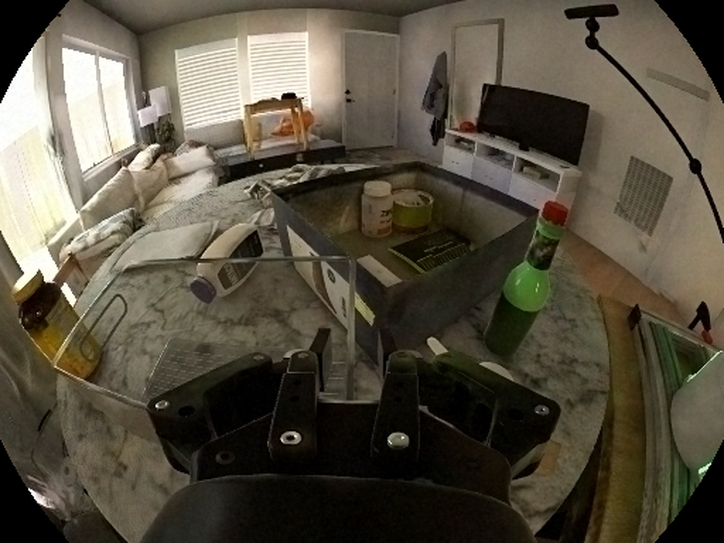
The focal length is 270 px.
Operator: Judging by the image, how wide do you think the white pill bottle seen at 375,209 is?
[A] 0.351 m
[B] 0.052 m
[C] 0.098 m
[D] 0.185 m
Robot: [B] 0.052 m
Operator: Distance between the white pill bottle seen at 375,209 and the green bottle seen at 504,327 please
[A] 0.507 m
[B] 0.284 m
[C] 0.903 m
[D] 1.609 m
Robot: [B] 0.284 m
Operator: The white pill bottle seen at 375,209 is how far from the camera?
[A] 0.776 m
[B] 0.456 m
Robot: [B] 0.456 m
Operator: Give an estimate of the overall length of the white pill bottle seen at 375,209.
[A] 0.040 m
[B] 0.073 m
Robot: [B] 0.073 m
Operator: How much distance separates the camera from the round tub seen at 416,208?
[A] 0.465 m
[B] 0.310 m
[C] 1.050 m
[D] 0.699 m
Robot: [A] 0.465 m
